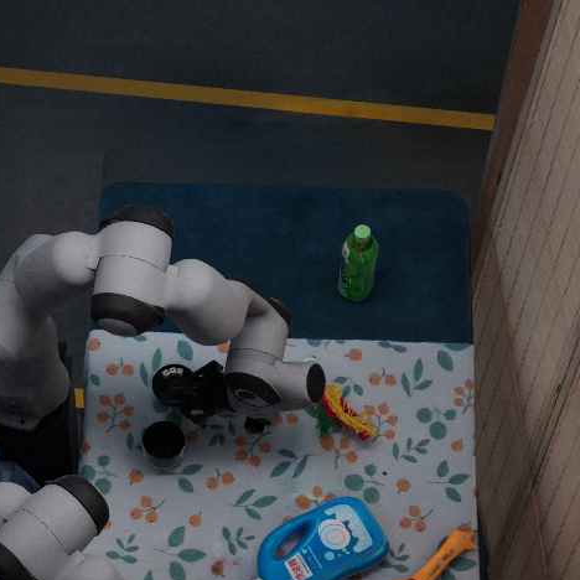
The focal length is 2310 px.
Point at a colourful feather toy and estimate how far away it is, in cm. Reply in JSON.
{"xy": [332, 403], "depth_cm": 423.7}
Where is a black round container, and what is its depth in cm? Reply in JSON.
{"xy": [170, 449], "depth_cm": 423.6}
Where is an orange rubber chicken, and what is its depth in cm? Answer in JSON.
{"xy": [451, 548], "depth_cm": 411.4}
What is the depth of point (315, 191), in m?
4.502
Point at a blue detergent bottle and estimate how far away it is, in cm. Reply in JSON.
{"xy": [330, 549], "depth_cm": 408.7}
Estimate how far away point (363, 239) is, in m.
4.202
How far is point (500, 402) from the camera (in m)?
4.610
